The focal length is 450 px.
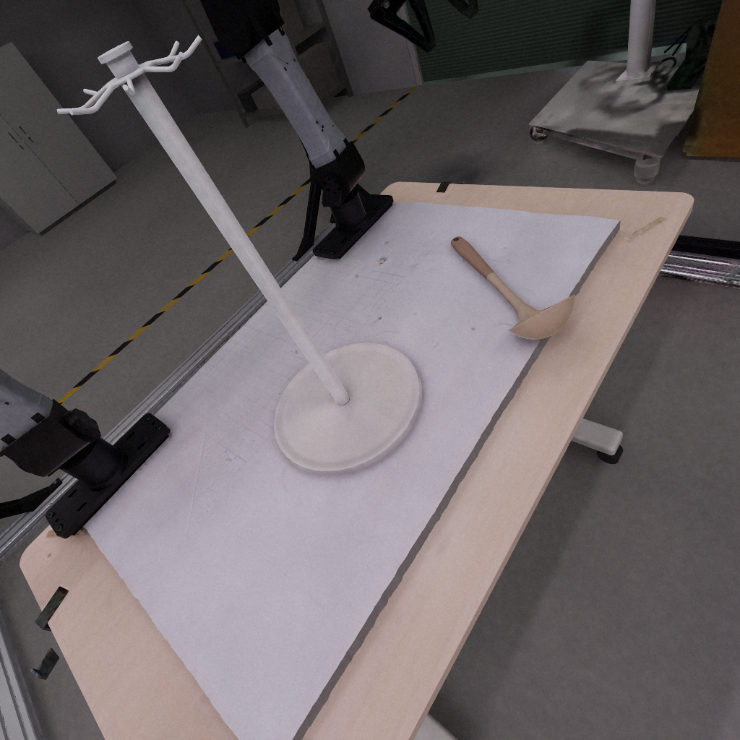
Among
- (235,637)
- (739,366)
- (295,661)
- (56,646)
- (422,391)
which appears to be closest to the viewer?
(295,661)

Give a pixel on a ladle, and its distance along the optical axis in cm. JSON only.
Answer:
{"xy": [532, 327], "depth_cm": 53.2}

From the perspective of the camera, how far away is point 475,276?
0.69 metres

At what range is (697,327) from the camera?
123.6cm

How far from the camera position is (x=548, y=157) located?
2.05 meters

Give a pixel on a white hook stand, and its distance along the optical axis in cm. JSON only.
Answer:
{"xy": [334, 390], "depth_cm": 57.5}

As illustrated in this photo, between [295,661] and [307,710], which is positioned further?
[295,661]

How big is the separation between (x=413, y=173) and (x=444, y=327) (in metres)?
2.02

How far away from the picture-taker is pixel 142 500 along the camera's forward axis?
628 mm

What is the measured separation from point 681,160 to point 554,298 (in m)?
1.62

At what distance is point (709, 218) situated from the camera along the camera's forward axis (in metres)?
1.48

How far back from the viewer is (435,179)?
227.5cm

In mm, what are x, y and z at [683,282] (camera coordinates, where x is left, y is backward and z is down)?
(-948, -1348, -265)

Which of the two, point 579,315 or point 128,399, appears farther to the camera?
point 128,399

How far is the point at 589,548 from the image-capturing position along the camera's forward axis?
3.206 feet

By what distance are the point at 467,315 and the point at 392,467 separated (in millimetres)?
255

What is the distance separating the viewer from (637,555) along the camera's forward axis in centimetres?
93.8

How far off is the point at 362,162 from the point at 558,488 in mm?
859

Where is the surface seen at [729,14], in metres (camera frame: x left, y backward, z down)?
(-1.125, -1.398, -1.112)
